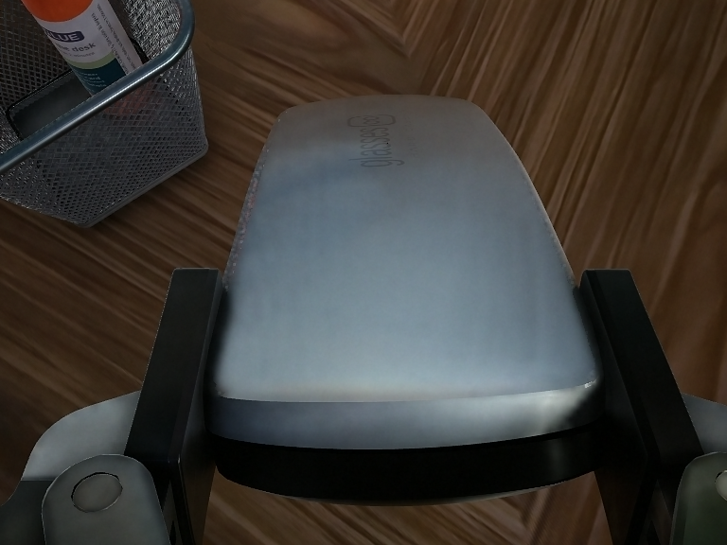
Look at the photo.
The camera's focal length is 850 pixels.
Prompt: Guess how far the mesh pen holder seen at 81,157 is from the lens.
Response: around 295 mm

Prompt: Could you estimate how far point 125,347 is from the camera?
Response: around 355 mm

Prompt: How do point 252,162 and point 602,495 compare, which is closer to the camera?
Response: point 602,495

